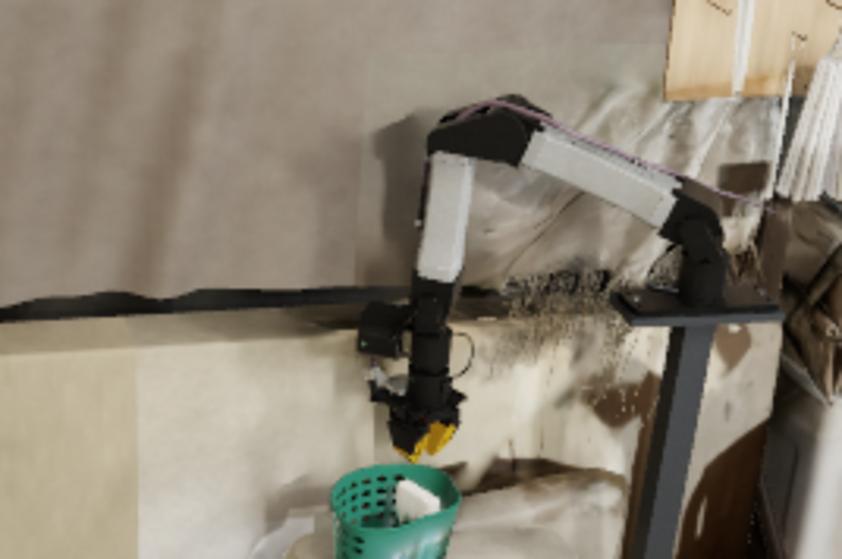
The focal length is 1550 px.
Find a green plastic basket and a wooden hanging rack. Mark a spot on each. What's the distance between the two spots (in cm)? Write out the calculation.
Green plastic basket: pixel (388, 541), depth ≈ 213.6 cm
Wooden hanging rack: pixel (708, 45), depth ≈ 217.7 cm
Gap across the image ≈ 82.6 cm
Depth gap = 217.7 − 213.6 = 4.1 cm
Straight-line distance = √(gap across the image² + depth gap²) = √(82.6² + 4.1²) = 82.7 cm
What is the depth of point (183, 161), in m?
2.03
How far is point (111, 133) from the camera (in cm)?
200.5
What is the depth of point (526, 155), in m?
1.94
